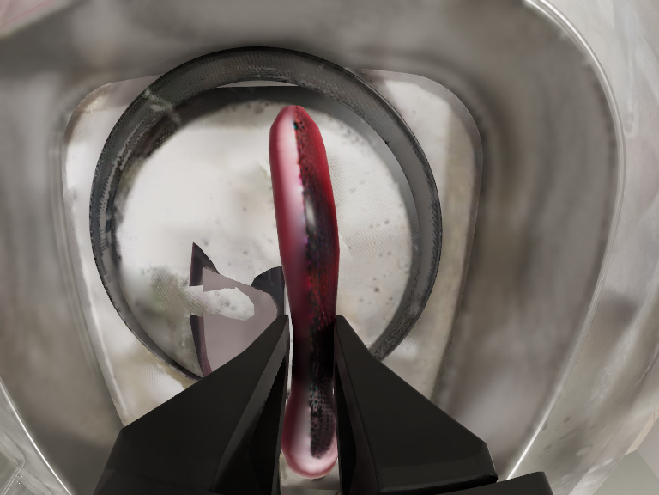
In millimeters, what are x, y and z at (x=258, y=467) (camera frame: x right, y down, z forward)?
(-21, 64, 79)

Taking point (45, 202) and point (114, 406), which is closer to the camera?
point (45, 202)

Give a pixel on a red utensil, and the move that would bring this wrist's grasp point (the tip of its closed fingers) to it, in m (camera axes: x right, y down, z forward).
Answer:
(311,272), offset (0.001, -0.022, -0.020)

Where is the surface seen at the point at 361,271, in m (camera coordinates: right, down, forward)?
(0.025, 0.019, 0.255)

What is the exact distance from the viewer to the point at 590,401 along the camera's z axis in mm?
155

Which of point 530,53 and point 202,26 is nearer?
point 530,53

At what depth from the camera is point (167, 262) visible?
253 mm

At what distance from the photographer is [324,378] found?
10.7cm

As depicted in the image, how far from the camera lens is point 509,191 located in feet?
0.71

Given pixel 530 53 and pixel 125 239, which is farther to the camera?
pixel 125 239

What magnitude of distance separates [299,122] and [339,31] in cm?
11.9

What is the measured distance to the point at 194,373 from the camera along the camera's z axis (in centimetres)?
27.5

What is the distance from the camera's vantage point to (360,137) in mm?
235

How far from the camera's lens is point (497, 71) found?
0.547 feet

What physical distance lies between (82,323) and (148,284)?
0.13 metres

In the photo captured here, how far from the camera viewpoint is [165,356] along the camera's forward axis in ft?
0.88

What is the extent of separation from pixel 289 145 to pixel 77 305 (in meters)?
0.34

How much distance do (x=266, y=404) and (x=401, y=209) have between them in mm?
186
